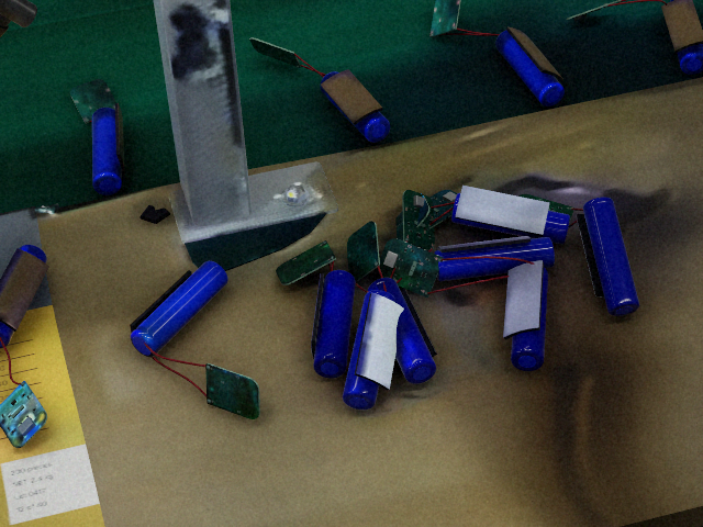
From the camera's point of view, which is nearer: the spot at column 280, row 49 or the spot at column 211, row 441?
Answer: the spot at column 211, row 441
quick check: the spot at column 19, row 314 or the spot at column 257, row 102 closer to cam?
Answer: the spot at column 19, row 314
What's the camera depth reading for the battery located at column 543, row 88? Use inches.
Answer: 39.1 inches
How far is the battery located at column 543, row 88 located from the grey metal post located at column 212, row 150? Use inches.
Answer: 9.3 inches
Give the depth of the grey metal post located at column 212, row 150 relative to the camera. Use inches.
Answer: 34.6 inches
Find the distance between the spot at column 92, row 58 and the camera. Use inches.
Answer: 41.5 inches
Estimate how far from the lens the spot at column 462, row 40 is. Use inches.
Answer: 41.7 inches
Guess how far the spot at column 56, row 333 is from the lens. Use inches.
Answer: 33.9 inches
